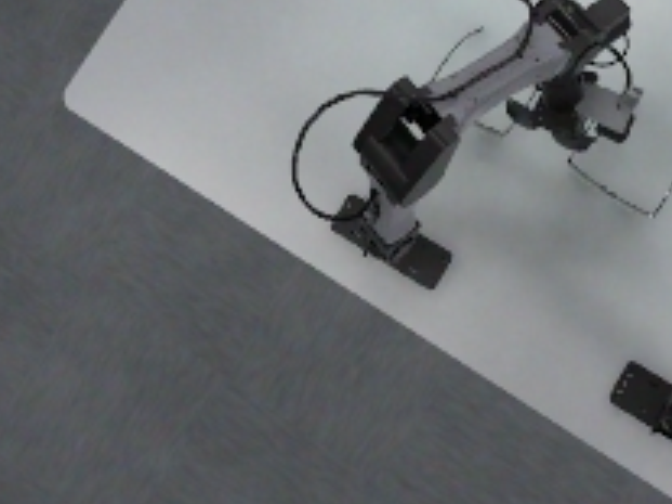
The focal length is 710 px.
Depth of the spot at pixel (426, 287) from the viewer? Use meters. -> 1.129
The spot at pixel (663, 177) — depth? Use meters. -> 1.057
How far is the spot at pixel (475, 216) from where the picture was taken? Use meters. -> 1.127
